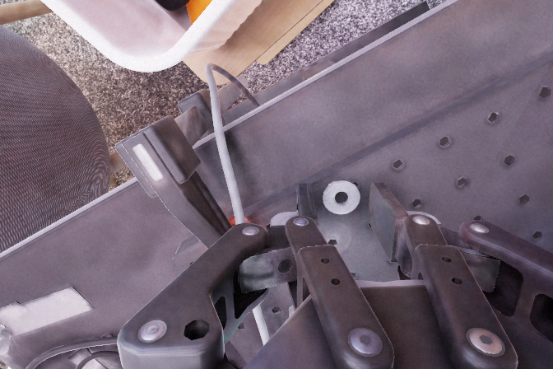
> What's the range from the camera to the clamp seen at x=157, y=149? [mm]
I'd estimate 138 mm.
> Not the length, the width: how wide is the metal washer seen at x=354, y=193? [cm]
1.9 cm wide.
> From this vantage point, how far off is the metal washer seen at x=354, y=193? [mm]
176 mm.
